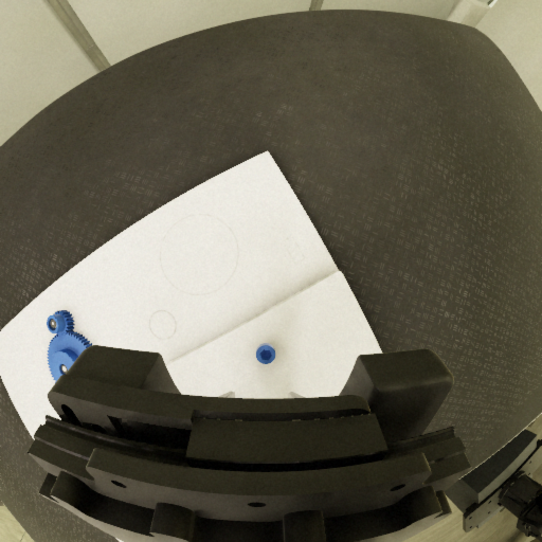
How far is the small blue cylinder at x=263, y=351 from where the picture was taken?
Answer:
~17.2 cm
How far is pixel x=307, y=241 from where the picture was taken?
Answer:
~20.1 cm
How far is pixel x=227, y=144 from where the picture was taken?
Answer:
~20.9 cm
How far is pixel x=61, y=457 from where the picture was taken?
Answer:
~2.8 cm
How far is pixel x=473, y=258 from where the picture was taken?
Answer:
~21.5 cm
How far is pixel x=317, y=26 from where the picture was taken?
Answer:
~22.4 cm
